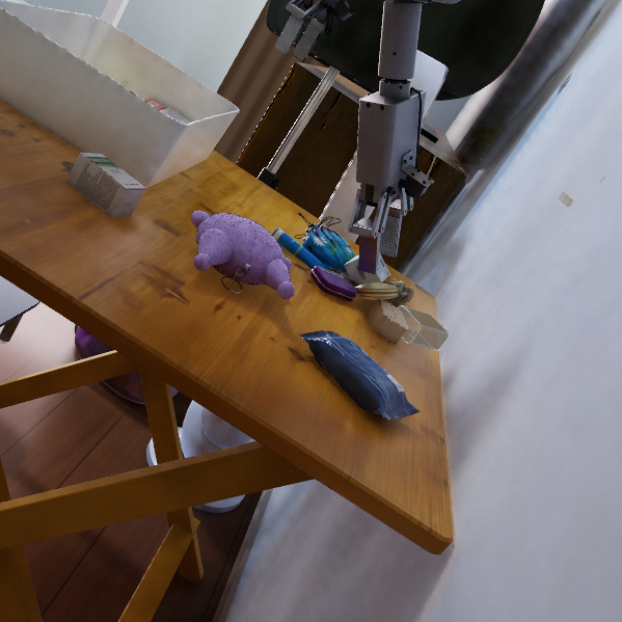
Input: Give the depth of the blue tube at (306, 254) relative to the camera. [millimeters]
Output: 911
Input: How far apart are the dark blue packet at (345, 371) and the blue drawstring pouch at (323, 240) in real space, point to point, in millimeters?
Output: 316
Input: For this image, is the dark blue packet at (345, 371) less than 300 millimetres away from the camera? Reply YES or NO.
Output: NO.
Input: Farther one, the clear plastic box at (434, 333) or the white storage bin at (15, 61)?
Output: clear plastic box
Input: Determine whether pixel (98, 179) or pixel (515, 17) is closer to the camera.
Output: pixel (98, 179)
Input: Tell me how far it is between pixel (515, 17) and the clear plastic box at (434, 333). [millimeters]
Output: 677
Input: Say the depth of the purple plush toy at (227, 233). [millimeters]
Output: 700
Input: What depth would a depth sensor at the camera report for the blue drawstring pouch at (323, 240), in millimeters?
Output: 933
